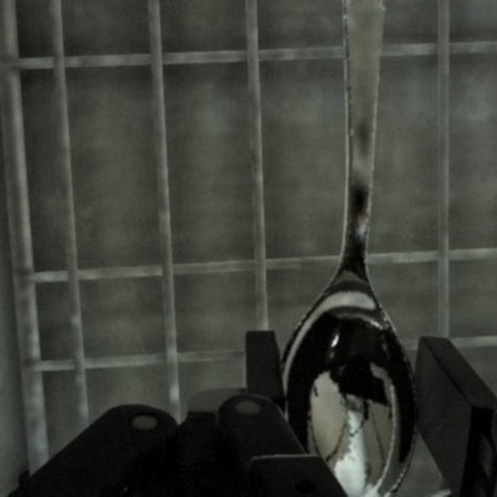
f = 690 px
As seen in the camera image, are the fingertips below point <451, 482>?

No.

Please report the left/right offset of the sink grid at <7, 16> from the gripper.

Left: 3.5 inches.

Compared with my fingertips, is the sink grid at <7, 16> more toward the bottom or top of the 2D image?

Top.

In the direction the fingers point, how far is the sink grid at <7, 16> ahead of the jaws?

1.8 inches.

